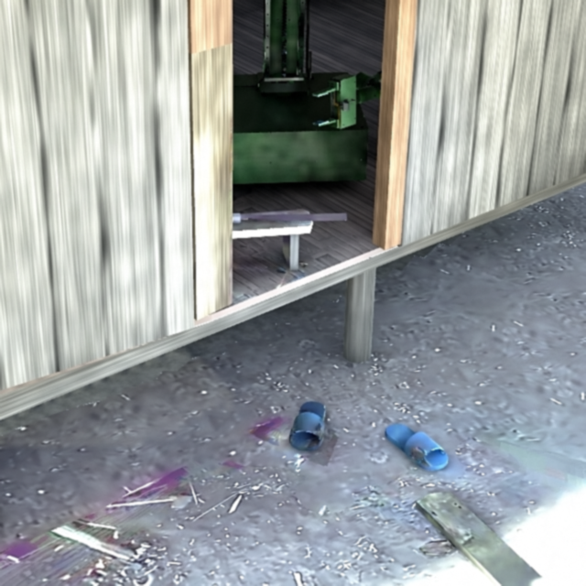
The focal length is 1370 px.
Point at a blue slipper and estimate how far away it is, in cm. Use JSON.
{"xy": [429, 453], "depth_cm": 430.8}
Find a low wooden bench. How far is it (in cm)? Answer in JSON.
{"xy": [276, 226], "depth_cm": 420.7}
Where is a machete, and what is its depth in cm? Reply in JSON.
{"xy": [283, 217], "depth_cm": 425.6}
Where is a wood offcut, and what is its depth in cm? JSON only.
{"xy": [485, 545], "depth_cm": 394.2}
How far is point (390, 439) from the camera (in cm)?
437.9
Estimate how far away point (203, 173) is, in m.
3.777
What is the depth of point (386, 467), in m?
4.274
